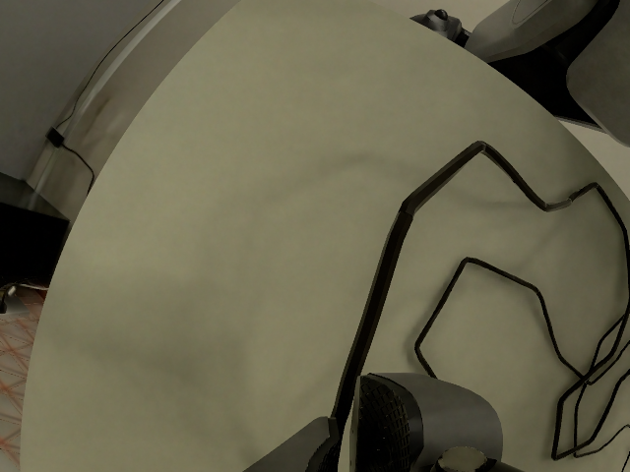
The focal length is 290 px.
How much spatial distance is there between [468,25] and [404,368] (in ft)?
5.423

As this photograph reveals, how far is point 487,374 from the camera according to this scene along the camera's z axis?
0.140 m

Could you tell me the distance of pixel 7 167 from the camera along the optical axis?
28.24 inches

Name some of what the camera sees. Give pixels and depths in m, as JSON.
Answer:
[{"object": "thin black cable", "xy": [442, 303], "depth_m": 0.138}]

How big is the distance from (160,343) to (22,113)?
135.2cm

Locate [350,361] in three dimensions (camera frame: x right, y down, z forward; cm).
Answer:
(1.0, 3.5, 7.7)

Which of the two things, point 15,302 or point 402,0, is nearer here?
point 15,302

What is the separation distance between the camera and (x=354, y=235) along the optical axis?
0.473 feet

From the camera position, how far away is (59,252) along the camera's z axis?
32.85 inches

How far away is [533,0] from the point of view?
0.204 m

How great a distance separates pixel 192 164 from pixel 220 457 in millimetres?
162

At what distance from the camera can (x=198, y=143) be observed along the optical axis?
0.475 feet

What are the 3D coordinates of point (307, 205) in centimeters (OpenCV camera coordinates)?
(-0.4, -1.5, 14.4)

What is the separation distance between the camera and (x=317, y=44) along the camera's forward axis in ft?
0.516

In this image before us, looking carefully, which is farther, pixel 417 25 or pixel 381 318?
pixel 417 25

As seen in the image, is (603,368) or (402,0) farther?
(402,0)

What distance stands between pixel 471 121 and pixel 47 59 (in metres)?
1.435

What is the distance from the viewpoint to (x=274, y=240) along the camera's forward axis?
14.1cm
